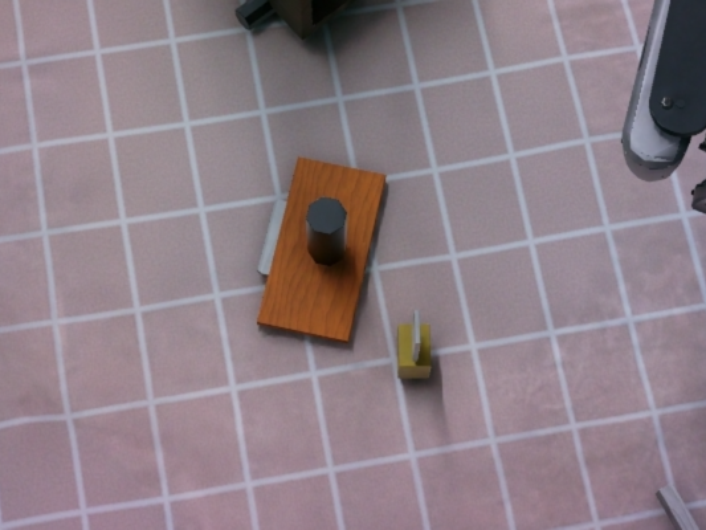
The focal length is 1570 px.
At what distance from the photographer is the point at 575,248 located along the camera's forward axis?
780mm

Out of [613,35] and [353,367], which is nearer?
[353,367]

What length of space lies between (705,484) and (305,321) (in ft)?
0.674

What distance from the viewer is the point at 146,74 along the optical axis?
0.810 meters

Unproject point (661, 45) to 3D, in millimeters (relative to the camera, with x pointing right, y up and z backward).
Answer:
(111, 79, -562)

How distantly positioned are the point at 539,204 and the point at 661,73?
9.18 inches

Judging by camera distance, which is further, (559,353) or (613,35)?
(613,35)

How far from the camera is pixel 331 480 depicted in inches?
29.16

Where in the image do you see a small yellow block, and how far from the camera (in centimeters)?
(420,342), 71.1 centimeters

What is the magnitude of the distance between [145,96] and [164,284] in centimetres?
10.3

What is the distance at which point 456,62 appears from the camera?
32.07 inches

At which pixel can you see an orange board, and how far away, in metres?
(329, 215), 0.730 metres

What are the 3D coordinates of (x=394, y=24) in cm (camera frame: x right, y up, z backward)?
(2.2, 12.6, -82.2)

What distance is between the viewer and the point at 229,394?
75.4 centimetres

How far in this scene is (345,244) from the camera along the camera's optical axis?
762 millimetres

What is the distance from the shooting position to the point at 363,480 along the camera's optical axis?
74.1 cm

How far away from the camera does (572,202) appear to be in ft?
2.588

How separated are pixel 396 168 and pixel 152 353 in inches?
6.07
